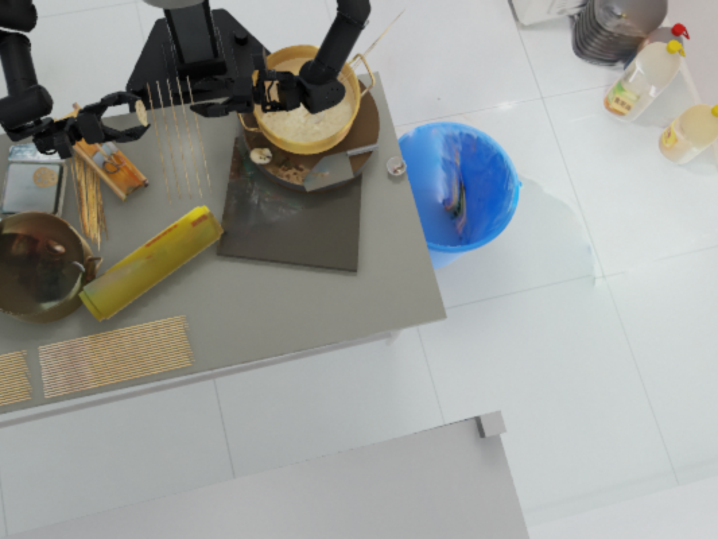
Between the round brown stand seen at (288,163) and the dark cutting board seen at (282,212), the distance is 0.14 m.
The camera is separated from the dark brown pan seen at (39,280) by 1.91 m.
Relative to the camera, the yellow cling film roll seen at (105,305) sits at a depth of 1.87 m.
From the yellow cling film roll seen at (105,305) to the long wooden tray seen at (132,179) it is 0.39 m.
